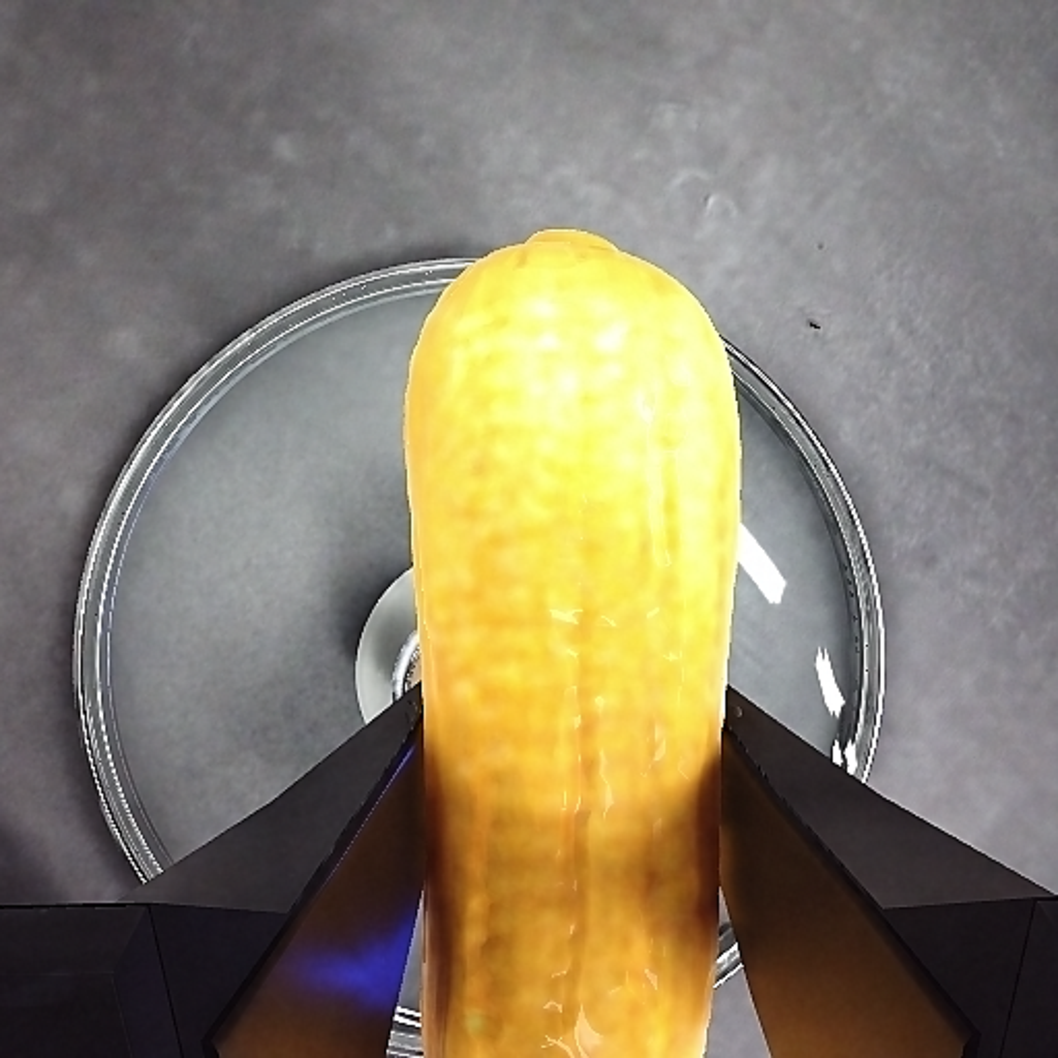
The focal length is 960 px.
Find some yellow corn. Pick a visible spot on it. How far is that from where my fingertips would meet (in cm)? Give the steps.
Where the fingertips would meet: at (565, 715), depth ≈ 13.4 cm
Yellow corn: at (544, 352), depth ≈ 10.2 cm
Forward = object depth − fingertip depth = 10.2 − 13.4 = -3.2 cm
Right of the fingertips ≈ -0.3 cm
Down from the fingertips ≈ -4.5 cm
Distance = √(forward² + right² + down²) = √((-3.2)² + (-0.3)² + (-4.5)²) = 5.5 cm
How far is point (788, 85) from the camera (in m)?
0.289
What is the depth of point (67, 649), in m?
0.286
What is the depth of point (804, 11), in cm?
28.9
